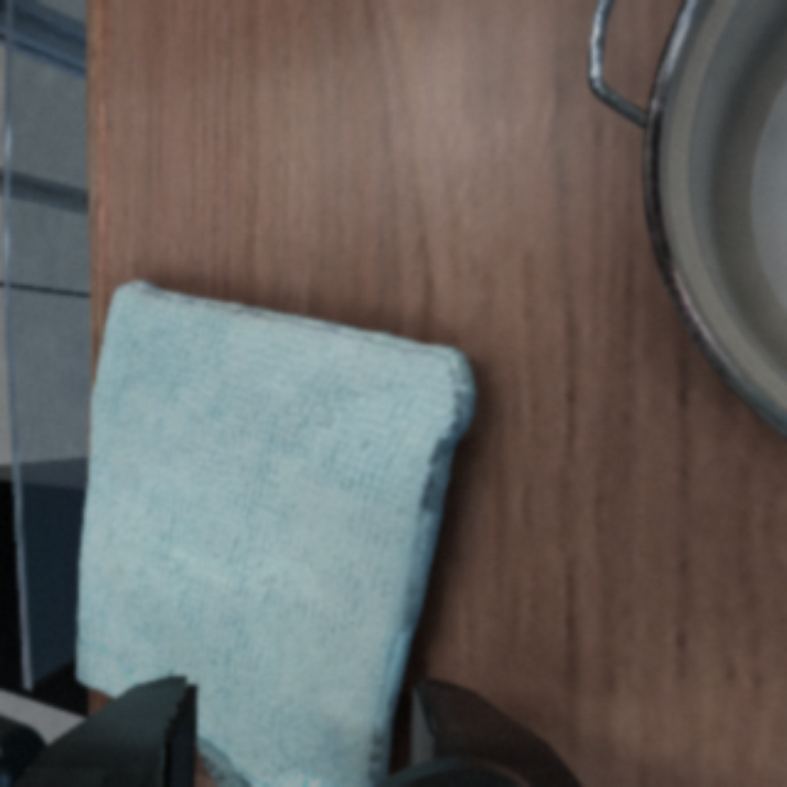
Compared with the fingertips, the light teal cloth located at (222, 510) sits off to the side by 20 mm to the left.
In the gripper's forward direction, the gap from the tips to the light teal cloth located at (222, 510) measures 37 mm.
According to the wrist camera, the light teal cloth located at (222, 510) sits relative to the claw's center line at 40 mm up.
